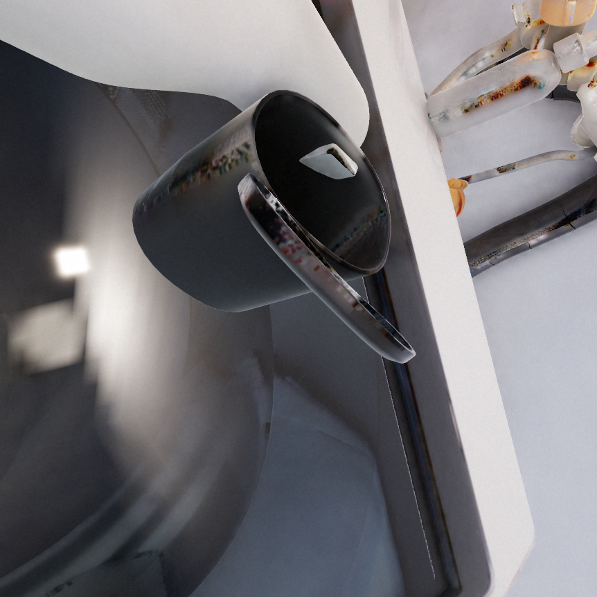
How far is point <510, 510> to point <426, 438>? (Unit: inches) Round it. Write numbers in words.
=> five inches
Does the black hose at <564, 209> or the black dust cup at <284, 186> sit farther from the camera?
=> the black hose
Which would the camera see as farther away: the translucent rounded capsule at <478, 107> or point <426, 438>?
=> the translucent rounded capsule at <478, 107>
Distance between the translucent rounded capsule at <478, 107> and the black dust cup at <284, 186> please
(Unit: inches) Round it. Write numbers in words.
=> ten inches
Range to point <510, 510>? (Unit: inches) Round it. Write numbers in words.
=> thirteen inches
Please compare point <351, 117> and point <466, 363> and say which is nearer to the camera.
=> point <351, 117>
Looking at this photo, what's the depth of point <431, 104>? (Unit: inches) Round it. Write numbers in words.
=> fifteen inches
